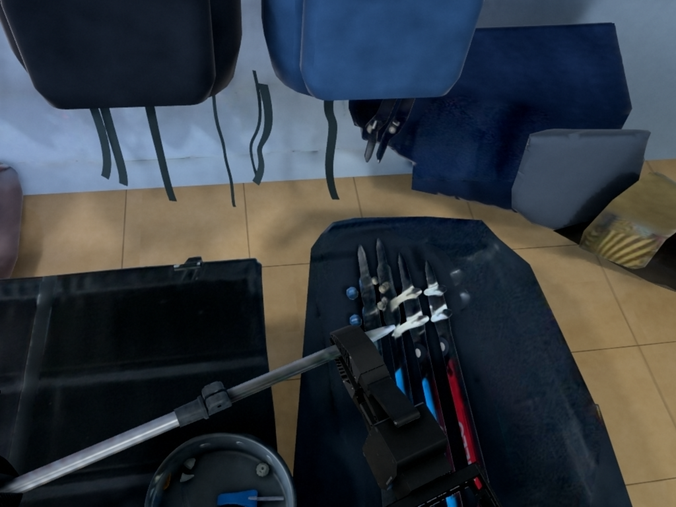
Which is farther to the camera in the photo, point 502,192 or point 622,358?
point 622,358

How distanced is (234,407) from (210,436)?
0.220ft

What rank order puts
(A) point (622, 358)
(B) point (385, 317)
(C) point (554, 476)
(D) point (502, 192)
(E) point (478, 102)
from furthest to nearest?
(A) point (622, 358) > (D) point (502, 192) > (E) point (478, 102) > (B) point (385, 317) > (C) point (554, 476)

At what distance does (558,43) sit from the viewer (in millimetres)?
1049

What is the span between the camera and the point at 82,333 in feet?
2.59

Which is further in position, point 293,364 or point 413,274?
point 413,274

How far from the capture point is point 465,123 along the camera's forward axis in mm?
1167

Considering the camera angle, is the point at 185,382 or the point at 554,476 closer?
the point at 185,382

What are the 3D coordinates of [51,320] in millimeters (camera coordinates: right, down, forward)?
(-375, 88, 795)

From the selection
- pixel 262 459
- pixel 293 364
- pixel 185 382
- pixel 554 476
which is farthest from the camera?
pixel 554 476

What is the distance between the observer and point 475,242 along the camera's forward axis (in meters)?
1.05

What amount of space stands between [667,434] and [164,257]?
1.24 meters

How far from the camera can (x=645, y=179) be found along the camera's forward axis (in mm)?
1022

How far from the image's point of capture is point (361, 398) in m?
0.61

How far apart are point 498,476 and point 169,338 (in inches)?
18.89

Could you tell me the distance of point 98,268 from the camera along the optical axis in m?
1.46

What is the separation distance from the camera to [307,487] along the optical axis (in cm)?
79.4

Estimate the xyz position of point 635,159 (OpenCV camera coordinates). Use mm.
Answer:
(531, -168, 1085)

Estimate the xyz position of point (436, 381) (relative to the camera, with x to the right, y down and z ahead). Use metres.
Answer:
(0.145, 0.189, 0.896)

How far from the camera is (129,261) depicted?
4.865ft

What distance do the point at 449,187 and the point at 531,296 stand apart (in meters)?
0.40

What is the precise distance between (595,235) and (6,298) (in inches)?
38.78

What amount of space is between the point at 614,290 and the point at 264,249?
2.983ft
